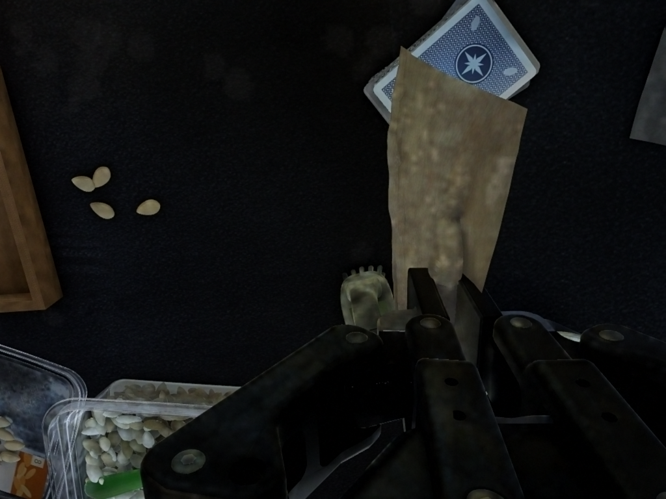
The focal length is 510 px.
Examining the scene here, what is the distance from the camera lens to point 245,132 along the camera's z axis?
1.206 ft

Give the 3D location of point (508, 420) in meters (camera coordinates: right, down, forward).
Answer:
(0.032, 0.031, 0.094)

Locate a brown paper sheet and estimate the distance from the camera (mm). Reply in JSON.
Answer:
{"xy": [471, 158], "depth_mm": 153}

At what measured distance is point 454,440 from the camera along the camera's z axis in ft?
0.259

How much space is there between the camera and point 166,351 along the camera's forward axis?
16.77 inches

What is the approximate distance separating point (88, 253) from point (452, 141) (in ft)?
1.085

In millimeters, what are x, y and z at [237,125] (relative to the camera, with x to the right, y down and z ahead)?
(-68, -89, 366)

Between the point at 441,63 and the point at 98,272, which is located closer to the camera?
the point at 441,63

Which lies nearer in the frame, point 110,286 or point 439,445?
point 439,445

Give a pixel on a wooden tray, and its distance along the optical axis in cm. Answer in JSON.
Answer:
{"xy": [40, 268], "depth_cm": 38.7}

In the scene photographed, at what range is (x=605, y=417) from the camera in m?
0.085

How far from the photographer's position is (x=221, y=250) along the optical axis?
0.396m

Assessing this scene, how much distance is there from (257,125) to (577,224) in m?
0.245

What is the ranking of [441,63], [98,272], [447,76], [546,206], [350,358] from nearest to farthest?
[350,358]
[447,76]
[441,63]
[546,206]
[98,272]

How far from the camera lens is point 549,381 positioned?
9.3cm

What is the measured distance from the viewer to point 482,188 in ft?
0.477

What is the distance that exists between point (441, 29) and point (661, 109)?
16.3 cm

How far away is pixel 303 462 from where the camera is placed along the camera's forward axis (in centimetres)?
10.5

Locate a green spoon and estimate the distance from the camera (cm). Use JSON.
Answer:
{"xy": [117, 481], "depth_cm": 40.8}
